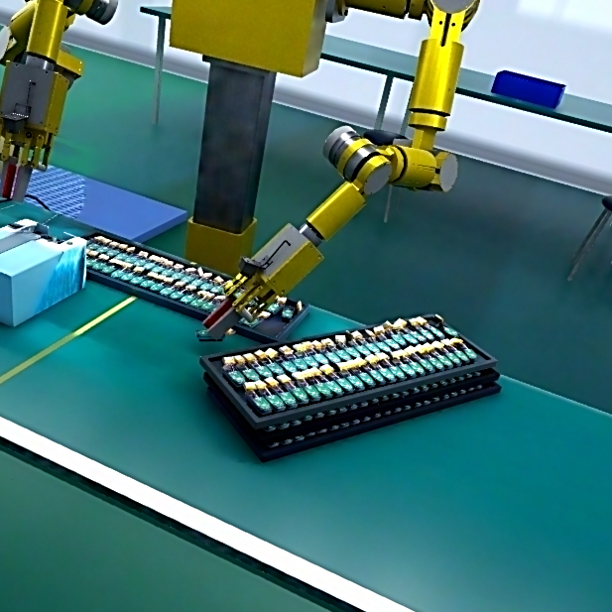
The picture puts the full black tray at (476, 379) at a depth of 1.092 m.
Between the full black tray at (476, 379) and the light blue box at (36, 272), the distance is 0.731 m.
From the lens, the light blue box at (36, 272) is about 1.029 m away.
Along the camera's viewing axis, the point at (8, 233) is 1.098 m out.
